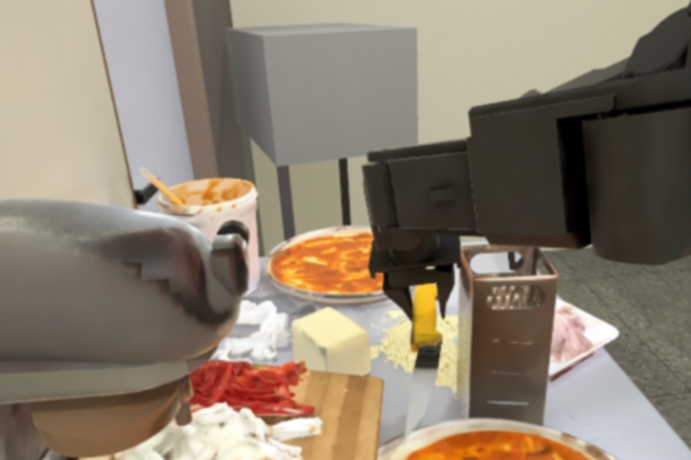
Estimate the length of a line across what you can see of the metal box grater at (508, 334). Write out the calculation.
Actual size ≈ 12.1 cm
Opposite edges: (458, 331), (552, 337)
Size in pixels = √((552 − 458)² + (337 − 331)²) = 94 px
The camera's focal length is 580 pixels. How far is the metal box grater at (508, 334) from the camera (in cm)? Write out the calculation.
Depth = focal length × actual size ÷ size in pixels = 580 × 12.1 ÷ 94 = 74.7 cm
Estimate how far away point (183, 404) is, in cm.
42.3
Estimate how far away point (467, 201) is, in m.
0.46
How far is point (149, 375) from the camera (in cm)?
37.3
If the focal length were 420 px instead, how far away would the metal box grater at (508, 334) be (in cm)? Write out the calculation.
Depth = focal length × actual size ÷ size in pixels = 420 × 12.1 ÷ 94 = 54.1 cm
